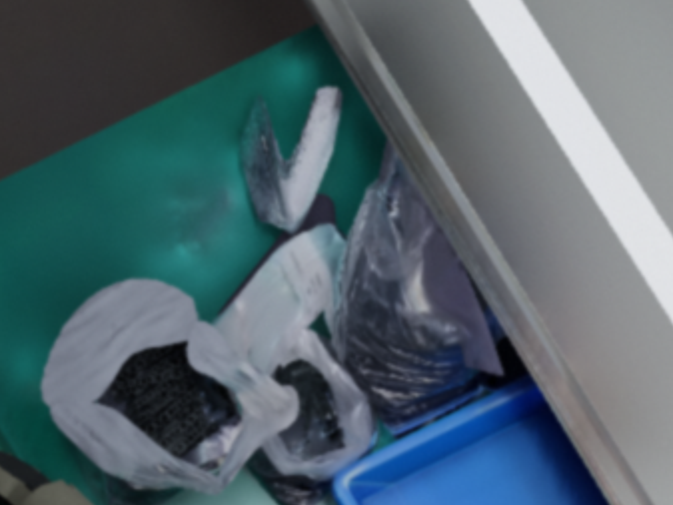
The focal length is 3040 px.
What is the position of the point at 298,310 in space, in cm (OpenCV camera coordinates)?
(-3.9, 5.9, 312.6)

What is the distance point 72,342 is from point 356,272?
0.293 metres

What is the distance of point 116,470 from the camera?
2.997 meters

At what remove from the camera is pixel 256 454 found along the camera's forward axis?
10.181 ft

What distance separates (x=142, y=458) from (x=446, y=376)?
0.316 m

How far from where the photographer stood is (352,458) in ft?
10.062

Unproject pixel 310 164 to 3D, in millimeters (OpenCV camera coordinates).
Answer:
(-27, -92, 3189)

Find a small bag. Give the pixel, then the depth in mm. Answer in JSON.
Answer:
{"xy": [272, 180], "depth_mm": 3201}

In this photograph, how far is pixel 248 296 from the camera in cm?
313.1

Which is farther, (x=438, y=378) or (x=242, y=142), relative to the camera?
(x=242, y=142)

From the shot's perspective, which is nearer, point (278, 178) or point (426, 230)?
point (426, 230)

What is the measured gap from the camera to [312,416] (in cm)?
312.4

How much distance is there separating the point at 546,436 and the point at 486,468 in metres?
0.072

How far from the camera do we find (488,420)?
10.225 ft

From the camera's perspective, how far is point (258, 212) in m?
3.209

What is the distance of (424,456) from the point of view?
10.217 ft

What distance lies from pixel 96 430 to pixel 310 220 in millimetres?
348
